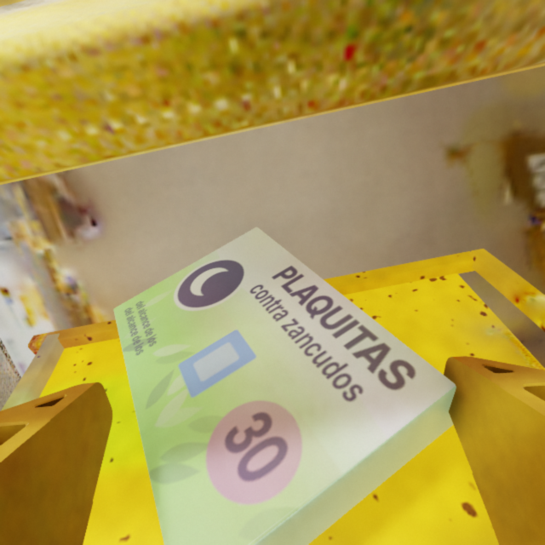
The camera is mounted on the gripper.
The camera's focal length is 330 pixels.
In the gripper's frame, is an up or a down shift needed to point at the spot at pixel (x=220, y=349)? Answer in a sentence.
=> Move the gripper down.
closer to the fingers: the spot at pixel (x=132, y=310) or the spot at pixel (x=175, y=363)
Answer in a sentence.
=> It's the spot at pixel (x=175, y=363) that's closer.
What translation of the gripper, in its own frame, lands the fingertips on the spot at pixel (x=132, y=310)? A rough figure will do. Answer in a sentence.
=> Go 7 cm left, 2 cm down and 7 cm forward.
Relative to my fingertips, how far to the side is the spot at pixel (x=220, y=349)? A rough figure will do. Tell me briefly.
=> For the spot at pixel (x=220, y=349): 2 cm left.
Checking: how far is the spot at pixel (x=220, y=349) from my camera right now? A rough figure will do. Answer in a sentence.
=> Its depth is about 12 cm.
